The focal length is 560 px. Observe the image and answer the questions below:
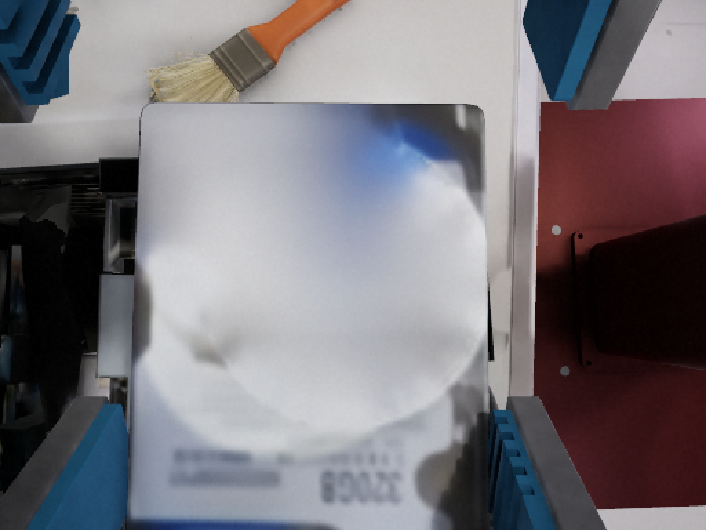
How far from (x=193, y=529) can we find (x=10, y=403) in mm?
201

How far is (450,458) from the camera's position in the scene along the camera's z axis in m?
0.108

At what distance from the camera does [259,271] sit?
111 millimetres

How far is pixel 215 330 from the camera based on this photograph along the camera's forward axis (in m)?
0.110

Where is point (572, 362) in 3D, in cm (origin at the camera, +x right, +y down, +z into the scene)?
(27.4, 12.1, 69.8)

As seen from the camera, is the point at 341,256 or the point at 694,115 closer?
the point at 341,256

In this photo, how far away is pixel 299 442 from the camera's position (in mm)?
108

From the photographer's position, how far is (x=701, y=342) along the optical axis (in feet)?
1.582

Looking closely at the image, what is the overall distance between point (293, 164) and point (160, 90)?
19.0 cm

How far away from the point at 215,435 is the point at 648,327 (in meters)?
0.562

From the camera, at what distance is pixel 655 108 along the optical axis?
2.386ft

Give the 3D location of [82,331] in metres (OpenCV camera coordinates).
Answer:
(-0.104, 0.026, 0.214)

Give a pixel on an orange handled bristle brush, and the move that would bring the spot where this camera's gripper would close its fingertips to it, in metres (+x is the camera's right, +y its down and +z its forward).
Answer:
(206, 76), offset (-0.065, -0.130, 0.171)

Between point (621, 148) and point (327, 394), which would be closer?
point (327, 394)

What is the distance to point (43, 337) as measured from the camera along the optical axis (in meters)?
0.215

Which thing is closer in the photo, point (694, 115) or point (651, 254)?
point (651, 254)

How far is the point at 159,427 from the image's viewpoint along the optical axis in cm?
10.8

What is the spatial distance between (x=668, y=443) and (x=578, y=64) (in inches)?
29.58
